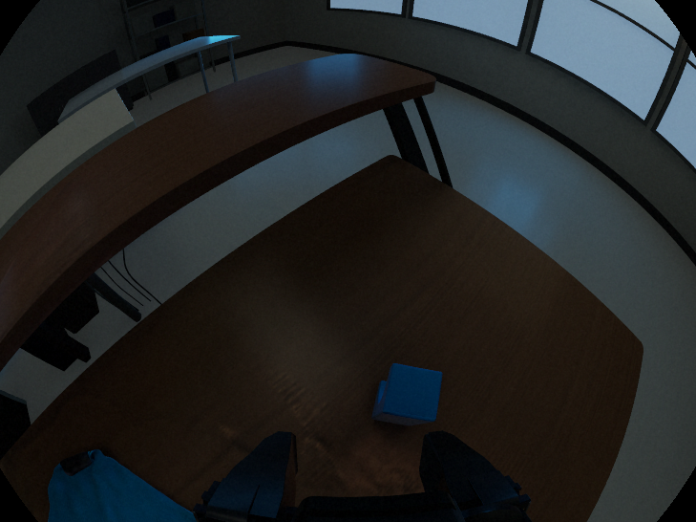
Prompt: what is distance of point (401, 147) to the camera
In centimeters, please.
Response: 35.8 centimeters

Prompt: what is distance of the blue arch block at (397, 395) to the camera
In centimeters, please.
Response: 13.7 centimeters

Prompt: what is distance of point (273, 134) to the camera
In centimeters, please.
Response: 15.8 centimeters

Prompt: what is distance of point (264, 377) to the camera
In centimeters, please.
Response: 19.7 centimeters

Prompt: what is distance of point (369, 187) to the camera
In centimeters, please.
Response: 32.8 centimeters

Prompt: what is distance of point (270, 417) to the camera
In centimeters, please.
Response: 17.9 centimeters

